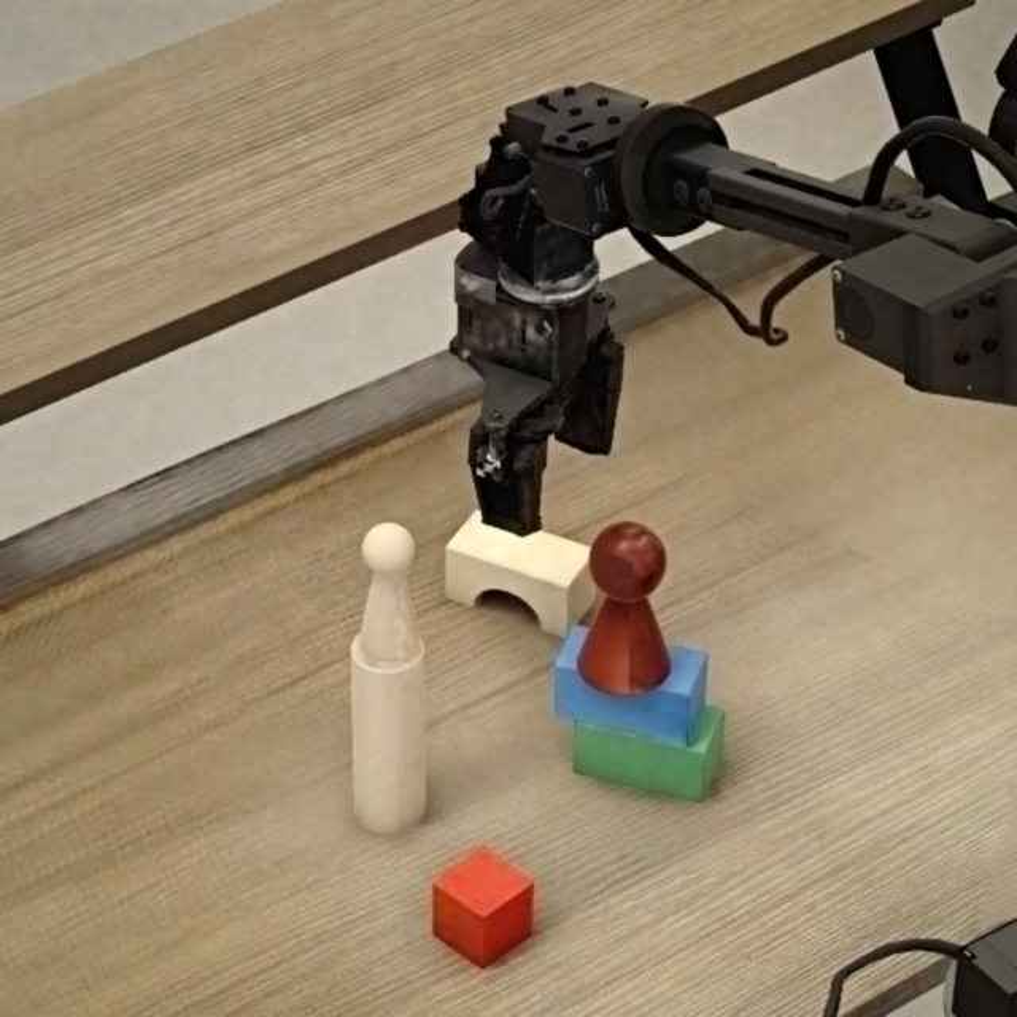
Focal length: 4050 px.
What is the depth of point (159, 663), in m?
1.750
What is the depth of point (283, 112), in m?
1.842
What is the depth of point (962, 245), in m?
1.344
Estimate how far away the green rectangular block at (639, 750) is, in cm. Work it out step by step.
True size ≈ 6.3 cm
Endpoints: (573, 748), (722, 754)
Size in pixels = √((722 - 573)² + (754 - 748)²) = 149 px
Depth = focal length · true size / size in pixels = 4050 · 6.3 / 149 = 171.2 cm
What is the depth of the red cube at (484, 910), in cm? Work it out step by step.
True size ≈ 4.1 cm
Endpoints: (453, 867), (513, 949)
Size in pixels = √((513 - 453)² + (949 - 867)²) = 102 px
Depth = focal length · true size / size in pixels = 4050 · 4.1 / 102 = 162.8 cm
